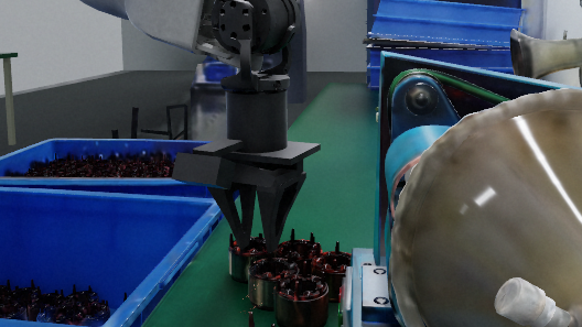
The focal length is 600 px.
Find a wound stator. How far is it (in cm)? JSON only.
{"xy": [293, 303], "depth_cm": 51.2}
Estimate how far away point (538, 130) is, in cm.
30.3
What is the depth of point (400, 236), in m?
0.324
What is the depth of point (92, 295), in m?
0.863
